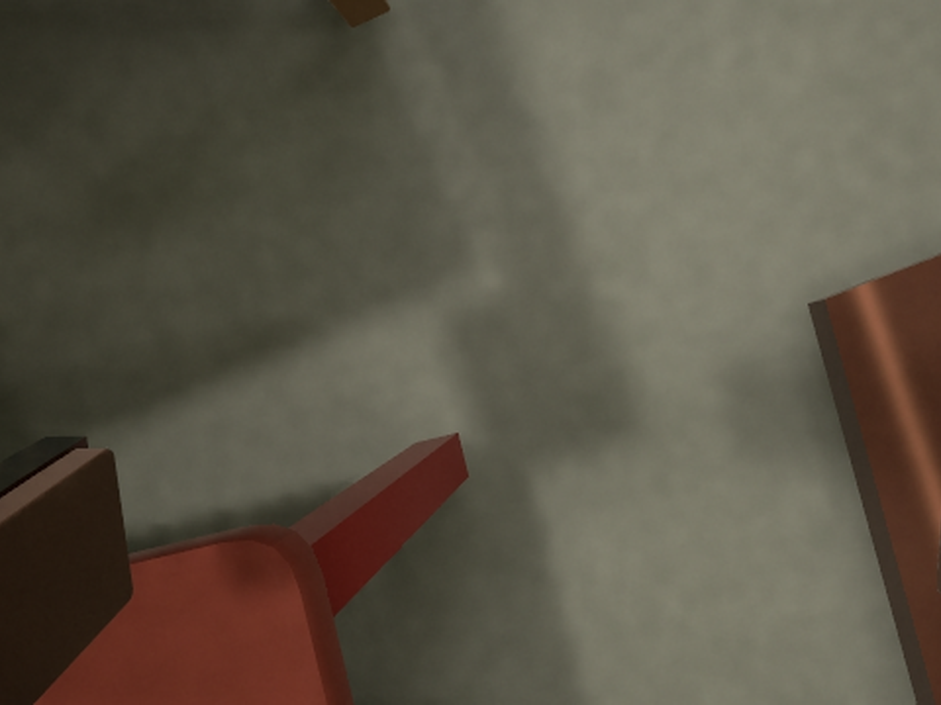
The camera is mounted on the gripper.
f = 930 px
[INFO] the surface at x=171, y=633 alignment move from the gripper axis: 165 mm left, 176 mm down.
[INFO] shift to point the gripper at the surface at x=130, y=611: 183 mm left, 167 mm down.
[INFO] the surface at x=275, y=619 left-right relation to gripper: Left.
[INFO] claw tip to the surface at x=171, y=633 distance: 365 mm.
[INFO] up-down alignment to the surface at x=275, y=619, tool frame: 169 mm down.
